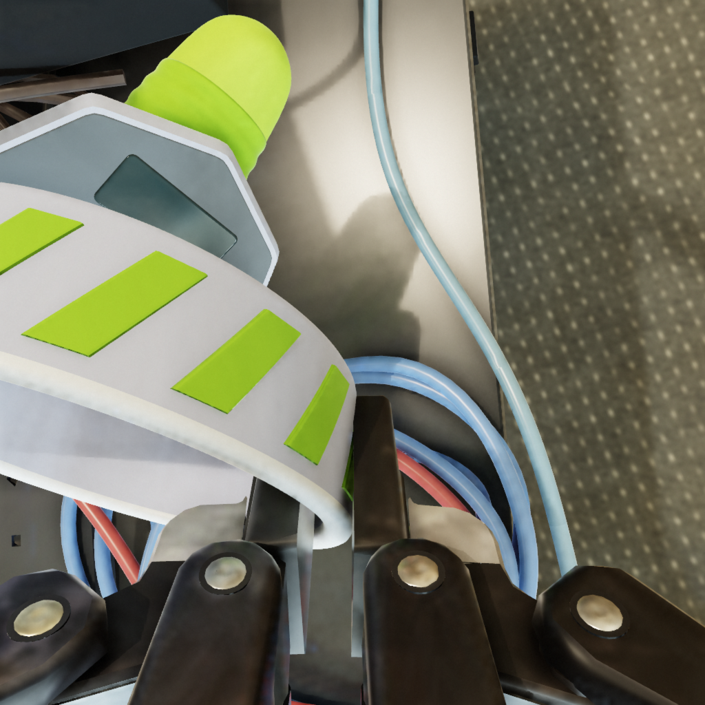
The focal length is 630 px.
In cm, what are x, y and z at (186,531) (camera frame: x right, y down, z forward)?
(-2.2, 2.4, 8.4)

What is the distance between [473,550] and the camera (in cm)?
8.0

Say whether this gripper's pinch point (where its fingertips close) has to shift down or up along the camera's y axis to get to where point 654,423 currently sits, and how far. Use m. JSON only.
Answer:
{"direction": "down", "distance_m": 0.082}

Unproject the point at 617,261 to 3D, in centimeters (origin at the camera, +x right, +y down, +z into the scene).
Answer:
(37.6, -12.9, 89.8)

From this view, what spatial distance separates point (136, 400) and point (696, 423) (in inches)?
37.12

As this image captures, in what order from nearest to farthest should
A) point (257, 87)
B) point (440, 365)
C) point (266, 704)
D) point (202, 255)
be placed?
point (266, 704) < point (202, 255) < point (257, 87) < point (440, 365)

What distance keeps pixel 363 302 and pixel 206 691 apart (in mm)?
183

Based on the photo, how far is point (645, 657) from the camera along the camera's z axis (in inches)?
2.39

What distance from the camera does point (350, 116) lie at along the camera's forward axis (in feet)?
0.78

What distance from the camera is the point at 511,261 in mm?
941

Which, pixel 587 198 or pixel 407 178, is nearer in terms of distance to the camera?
pixel 407 178

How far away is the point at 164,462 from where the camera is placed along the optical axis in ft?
0.47

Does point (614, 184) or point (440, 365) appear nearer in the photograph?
point (440, 365)

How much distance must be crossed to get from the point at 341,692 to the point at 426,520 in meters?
0.18

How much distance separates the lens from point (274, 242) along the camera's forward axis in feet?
0.50

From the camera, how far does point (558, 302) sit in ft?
3.02

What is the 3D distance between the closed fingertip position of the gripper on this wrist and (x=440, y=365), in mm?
115

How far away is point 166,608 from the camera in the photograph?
2.60 inches

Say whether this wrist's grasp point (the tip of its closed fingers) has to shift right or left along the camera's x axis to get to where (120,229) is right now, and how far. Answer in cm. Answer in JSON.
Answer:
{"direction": "left", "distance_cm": 2.4}

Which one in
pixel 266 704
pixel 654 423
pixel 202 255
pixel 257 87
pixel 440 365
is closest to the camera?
pixel 266 704

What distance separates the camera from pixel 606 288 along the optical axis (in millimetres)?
902

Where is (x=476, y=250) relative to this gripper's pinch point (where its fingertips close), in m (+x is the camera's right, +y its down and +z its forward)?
(0.047, -0.051, 0.106)

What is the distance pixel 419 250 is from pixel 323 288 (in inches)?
1.52

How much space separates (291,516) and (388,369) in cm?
14.0

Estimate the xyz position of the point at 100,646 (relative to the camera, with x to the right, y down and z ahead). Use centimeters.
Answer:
(-2.6, 3.0, 6.5)

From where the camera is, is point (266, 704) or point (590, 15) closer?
point (266, 704)

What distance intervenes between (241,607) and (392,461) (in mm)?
33
